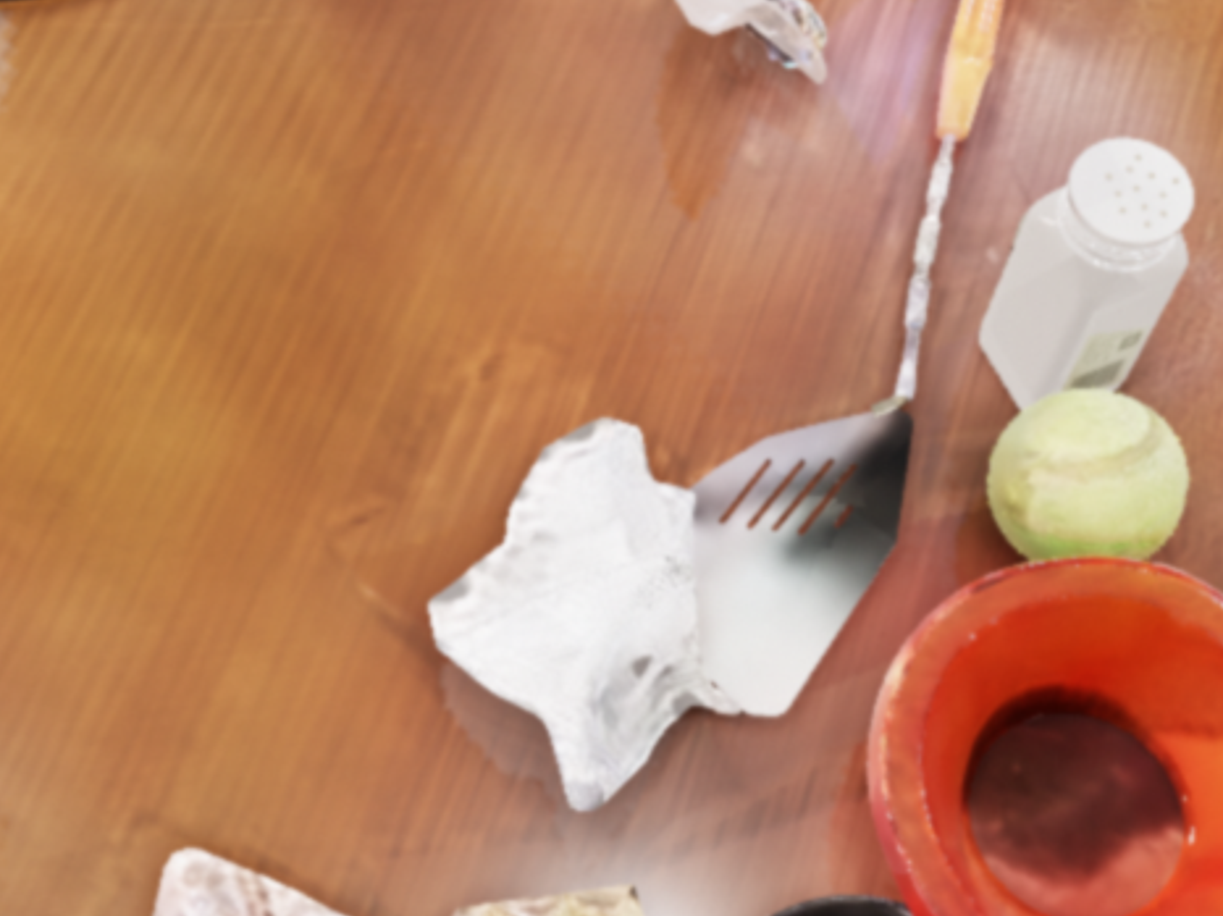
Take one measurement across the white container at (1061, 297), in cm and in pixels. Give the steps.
Actual span ≈ 5.5 cm
Edge pixels: (1000, 279), (1146, 340)
Span in the image = √((1146 - 1000)² + (340 - 279)²) = 158 px
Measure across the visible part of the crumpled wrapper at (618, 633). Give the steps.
Actual span ≈ 9.1 cm
Edge pixels: (511, 507), (684, 710)
Span in the image = √((684 - 511)² + (710 - 507)²) = 267 px
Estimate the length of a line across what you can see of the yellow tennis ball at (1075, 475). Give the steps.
Actual span ≈ 6.3 cm
Edge pixels: (990, 475), (1188, 475)
Span in the image = 1188 - 990 = 198 px
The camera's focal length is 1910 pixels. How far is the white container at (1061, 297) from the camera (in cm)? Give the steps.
Distance = focal length × actual span / span in the image = 1910 × 5.5 / 158 = 66.5 cm
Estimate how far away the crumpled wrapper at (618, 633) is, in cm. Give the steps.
Distance = focal length × actual span / span in the image = 1910 × 9.1 / 267 = 65.1 cm
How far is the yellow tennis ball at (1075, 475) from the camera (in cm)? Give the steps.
Distance = focal length × actual span / span in the image = 1910 × 6.3 / 198 = 60.8 cm
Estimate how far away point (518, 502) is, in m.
0.654
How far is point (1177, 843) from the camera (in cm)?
62.5
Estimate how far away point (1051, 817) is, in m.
0.625
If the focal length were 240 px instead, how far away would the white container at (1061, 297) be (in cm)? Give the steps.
Distance = focal length × actual span / span in the image = 240 × 5.5 / 158 = 8.4 cm
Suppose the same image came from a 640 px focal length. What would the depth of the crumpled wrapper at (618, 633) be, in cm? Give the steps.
Distance = focal length × actual span / span in the image = 640 × 9.1 / 267 = 21.8 cm
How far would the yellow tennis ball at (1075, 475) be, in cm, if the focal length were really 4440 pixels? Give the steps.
Distance = focal length × actual span / span in the image = 4440 × 6.3 / 198 = 141.3 cm
